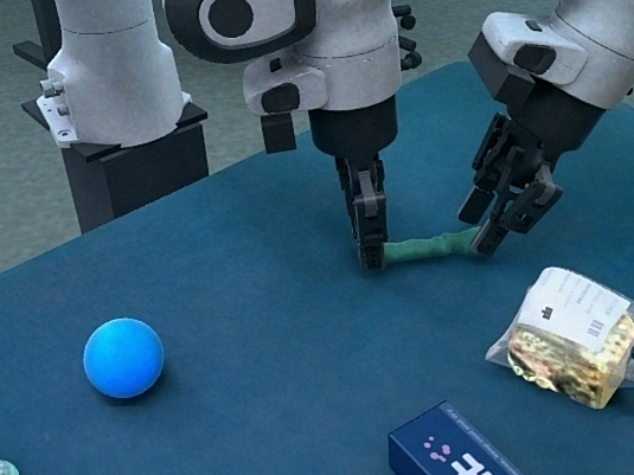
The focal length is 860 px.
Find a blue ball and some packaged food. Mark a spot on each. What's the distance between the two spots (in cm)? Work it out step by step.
Blue ball: at (119, 365), depth ~ 65.3 cm
Packaged food: at (593, 354), depth ~ 62.4 cm
Difference in the image plane ~ 35.1 cm
Depth difference = 65.3 - 62.4 = 2.9 cm
Distance = sqrt(difference in the image plane**2 + depth difference**2) = sqrt(35.1**2 + 2.9**2) = 35.2 cm
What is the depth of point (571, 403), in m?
0.65
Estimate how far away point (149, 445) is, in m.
0.64
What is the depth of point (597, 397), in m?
0.64
